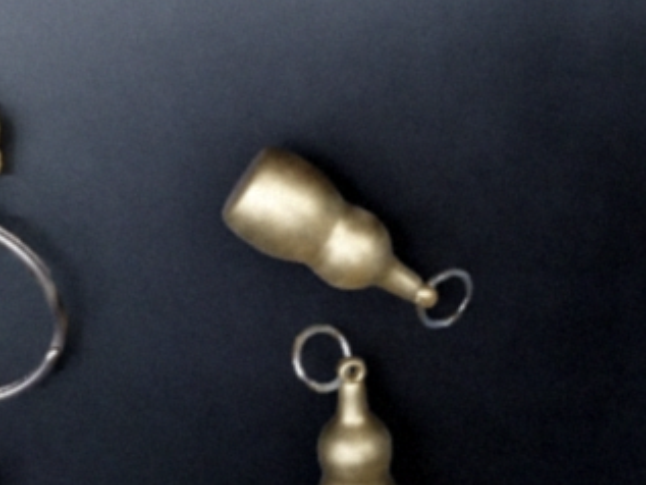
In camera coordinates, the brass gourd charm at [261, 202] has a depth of 9 centimeters.
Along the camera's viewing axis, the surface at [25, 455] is 11 centimeters out.
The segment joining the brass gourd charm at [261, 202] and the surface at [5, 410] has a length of 5 centimeters.
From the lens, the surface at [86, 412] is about 11 centimeters away.
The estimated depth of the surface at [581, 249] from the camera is 10 centimeters.
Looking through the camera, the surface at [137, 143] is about 10 centimeters away.
